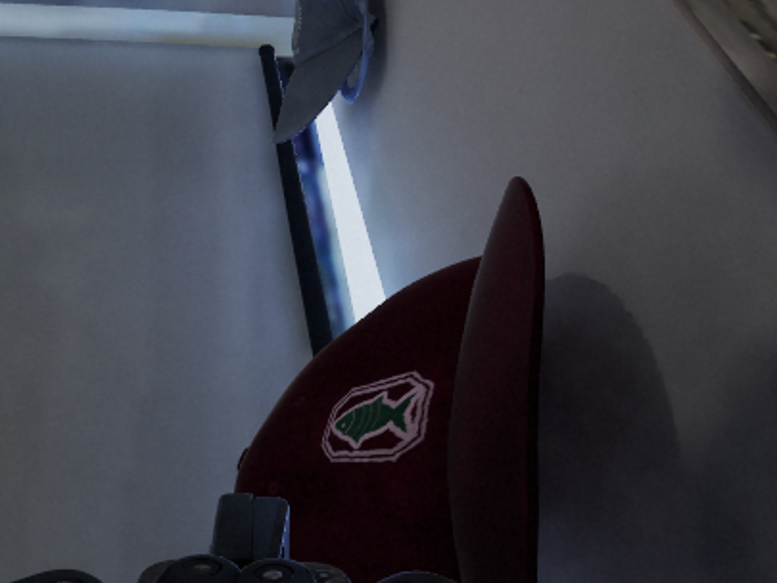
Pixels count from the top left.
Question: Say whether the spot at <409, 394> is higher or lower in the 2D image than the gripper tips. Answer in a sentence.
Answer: The spot at <409, 394> is higher in the 2D image.

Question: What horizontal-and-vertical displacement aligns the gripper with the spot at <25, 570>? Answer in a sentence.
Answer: Move 0.17 m left and 0.15 m down.

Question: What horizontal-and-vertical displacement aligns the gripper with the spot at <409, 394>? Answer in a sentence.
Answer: Move 0.05 m right and 0.01 m up.

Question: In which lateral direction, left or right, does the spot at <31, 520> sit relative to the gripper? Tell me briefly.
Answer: left

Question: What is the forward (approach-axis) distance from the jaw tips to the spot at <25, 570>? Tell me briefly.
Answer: About 0.34 m along the axis.

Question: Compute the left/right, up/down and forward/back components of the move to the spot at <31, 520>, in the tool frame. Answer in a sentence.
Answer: Move 0.17 m left, 0.12 m down and 0.36 m forward.

